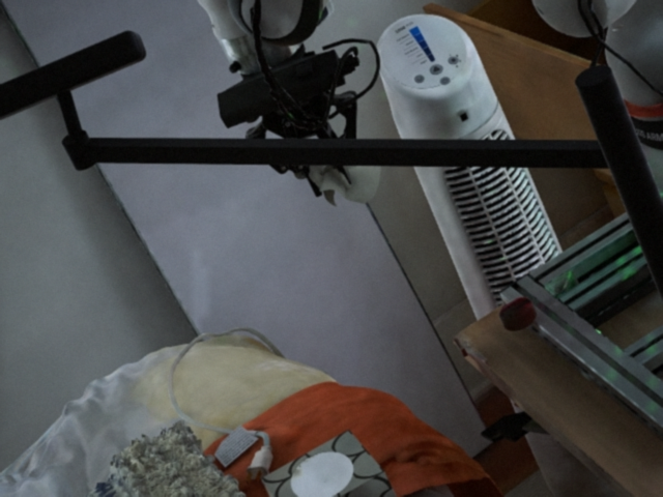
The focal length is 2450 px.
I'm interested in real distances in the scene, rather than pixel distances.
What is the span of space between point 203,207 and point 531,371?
1010 millimetres

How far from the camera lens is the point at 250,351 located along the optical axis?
3171mm

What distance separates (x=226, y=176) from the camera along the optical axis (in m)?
3.646

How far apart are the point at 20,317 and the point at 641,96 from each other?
4.138ft

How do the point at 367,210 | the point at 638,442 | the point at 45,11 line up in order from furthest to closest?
1. the point at 367,210
2. the point at 45,11
3. the point at 638,442

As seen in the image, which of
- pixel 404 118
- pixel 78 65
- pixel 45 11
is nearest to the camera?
pixel 78 65

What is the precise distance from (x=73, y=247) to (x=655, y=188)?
1.708 m

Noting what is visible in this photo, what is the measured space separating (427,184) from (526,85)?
523 mm

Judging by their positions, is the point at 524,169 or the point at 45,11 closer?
the point at 524,169

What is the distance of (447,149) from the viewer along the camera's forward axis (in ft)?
6.928

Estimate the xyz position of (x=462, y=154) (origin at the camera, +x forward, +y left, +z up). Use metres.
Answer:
(2.107, -0.113, 0.081)

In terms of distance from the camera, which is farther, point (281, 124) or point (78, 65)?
point (281, 124)

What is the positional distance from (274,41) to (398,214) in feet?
4.537

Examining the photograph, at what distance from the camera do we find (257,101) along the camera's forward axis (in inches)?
102.81

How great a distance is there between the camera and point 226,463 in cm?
291.2

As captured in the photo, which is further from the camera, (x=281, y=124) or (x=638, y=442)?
(x=281, y=124)

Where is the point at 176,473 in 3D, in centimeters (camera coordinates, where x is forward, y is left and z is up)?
(279.2, 17.6, -25.6)

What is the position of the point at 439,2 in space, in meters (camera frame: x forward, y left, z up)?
(3.827, -0.169, 0.384)

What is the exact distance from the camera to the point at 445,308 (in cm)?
399.1

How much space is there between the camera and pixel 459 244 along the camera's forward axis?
3.091 meters

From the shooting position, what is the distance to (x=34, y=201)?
140.77 inches

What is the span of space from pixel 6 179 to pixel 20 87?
1.230 m

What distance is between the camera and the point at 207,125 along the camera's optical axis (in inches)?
142.37
